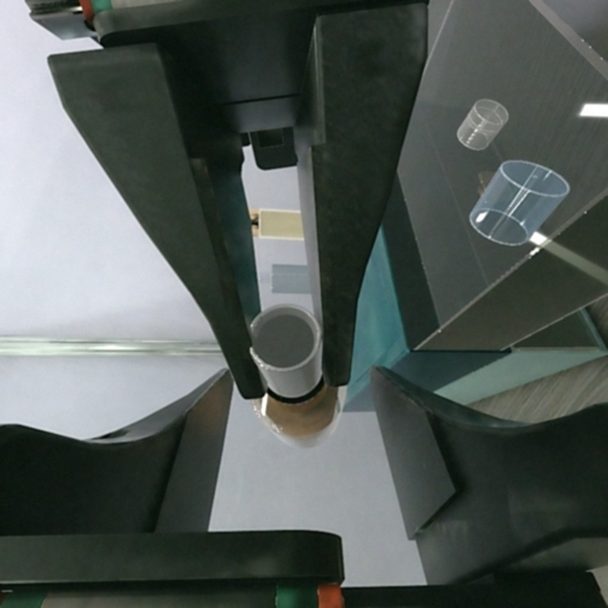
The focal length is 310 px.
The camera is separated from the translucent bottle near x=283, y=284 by 16.1 inches.
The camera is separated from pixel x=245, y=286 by 3.1 inches.
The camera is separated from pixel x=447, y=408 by 3.4 inches.
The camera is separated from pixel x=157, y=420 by 3.3 inches.
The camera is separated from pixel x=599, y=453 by 1.4 inches.
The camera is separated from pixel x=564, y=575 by 2.4 inches.
